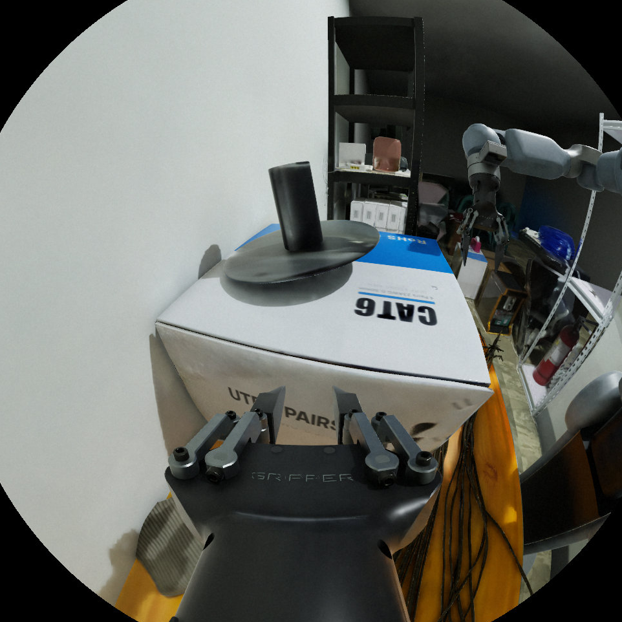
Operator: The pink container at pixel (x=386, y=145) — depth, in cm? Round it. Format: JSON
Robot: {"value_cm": 92}
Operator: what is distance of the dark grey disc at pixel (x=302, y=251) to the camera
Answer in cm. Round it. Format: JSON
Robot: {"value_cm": 32}
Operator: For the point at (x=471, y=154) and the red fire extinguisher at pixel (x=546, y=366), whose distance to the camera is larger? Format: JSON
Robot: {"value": "red fire extinguisher at pixel (x=546, y=366)"}
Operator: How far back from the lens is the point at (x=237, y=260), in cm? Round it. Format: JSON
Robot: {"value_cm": 35}
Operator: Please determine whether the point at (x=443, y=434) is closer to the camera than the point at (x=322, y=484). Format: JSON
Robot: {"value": false}
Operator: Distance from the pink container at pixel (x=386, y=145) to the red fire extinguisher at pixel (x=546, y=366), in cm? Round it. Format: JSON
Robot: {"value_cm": 156}
